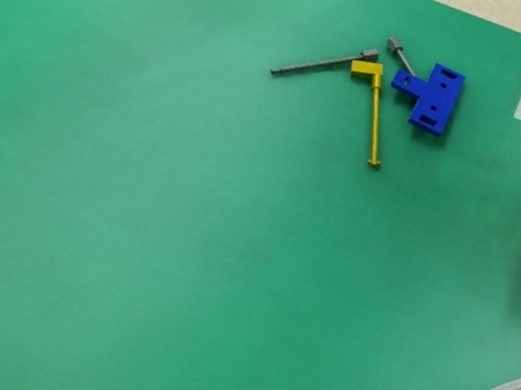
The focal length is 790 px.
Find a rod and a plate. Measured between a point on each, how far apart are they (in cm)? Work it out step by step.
Rod: at (367, 53), depth ≈ 83.3 cm
Plate: at (438, 85), depth ≈ 81.2 cm
Gap in the image plane ≈ 7.8 cm
Depth gap = 83.3 - 81.2 = 2.1 cm
Distance = sqrt(gap in the image plane^2 + depth gap^2) = sqrt(7.8^2 + 2.1^2) = 8.1 cm
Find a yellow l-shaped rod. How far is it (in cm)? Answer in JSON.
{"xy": [362, 70], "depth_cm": 81.9}
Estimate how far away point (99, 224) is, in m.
0.681
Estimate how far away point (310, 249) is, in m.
0.682
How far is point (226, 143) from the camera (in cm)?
75.3
